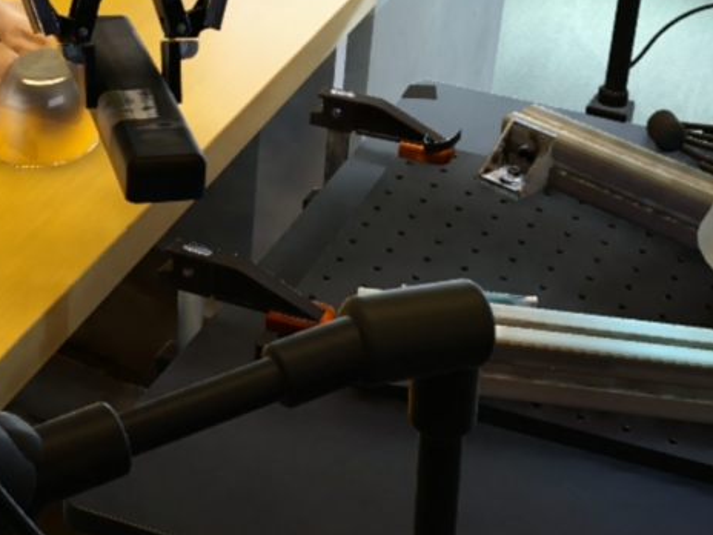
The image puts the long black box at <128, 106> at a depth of 0.868 m.
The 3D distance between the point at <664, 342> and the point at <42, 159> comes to 0.459 m.
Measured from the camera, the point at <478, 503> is 0.806 m away.
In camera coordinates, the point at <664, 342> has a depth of 0.869 m.
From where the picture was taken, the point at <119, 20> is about 0.974 m away.
